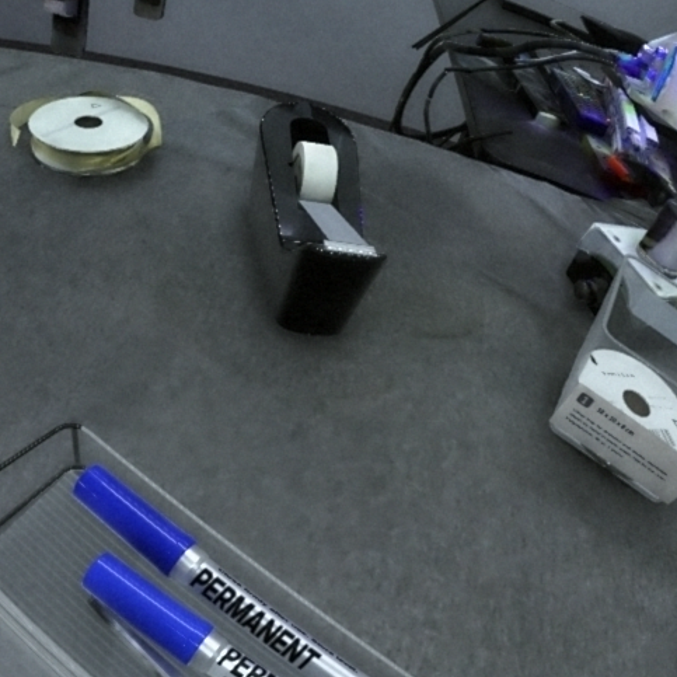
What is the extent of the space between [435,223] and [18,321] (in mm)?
295

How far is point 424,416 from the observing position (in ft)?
1.105

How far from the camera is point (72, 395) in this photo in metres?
0.281

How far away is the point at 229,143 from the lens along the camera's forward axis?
1.573ft

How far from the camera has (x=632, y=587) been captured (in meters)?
0.297

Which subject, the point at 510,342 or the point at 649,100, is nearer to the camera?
the point at 510,342

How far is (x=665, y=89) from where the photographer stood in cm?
68.7

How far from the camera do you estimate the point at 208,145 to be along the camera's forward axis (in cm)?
47.0

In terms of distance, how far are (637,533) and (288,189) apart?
26.6 cm

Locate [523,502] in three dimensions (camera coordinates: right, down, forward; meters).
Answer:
(0.093, 0.079, 0.316)

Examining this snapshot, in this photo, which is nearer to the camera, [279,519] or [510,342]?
[279,519]

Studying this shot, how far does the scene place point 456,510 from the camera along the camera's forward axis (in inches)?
11.83

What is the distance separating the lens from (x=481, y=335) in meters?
0.397

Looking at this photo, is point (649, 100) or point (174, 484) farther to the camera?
point (649, 100)

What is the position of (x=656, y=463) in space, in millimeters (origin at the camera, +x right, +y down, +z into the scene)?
(169, 62, 321)

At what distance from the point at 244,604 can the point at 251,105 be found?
435 millimetres

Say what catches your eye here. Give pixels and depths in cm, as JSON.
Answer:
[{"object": "ribbon spool", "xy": [66, 129], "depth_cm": 40.3}, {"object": "black tape dispenser", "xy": [295, 182], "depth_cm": 36.7}]

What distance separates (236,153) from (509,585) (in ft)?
1.134
